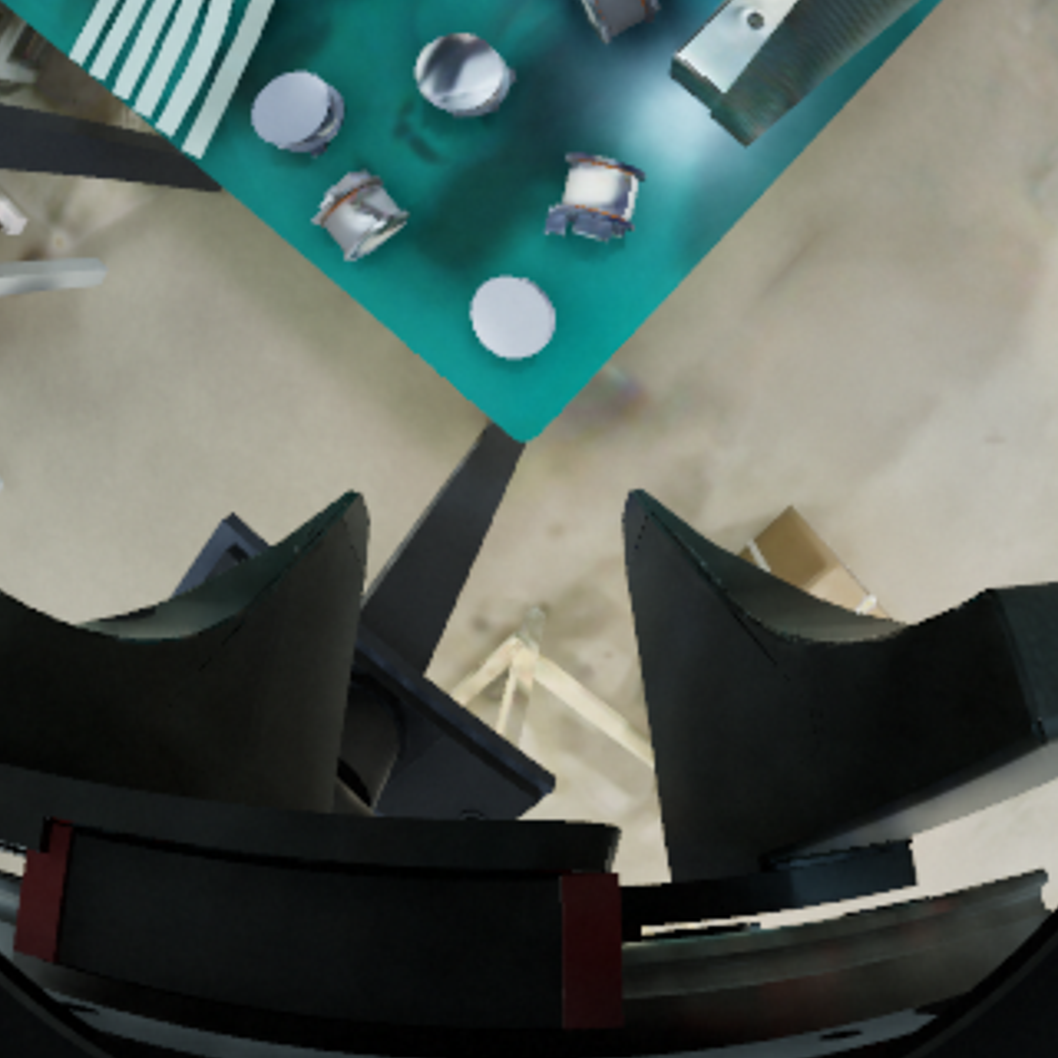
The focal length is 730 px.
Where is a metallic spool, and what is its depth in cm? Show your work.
Pixel: (368, 209)
Opposite edges: (334, 234), (385, 192)
Span in the image = sqrt((385 - 334)^2 + (234 - 192)^2) = 66 px
True span ≈ 2.7 cm
Depth = focal length * true span / span in the image = 730 * 2.7 / 66 = 29.9 cm
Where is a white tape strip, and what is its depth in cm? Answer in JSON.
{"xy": [206, 47], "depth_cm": 28.9}
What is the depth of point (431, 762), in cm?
35.9
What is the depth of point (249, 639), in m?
0.086
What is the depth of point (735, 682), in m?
0.084
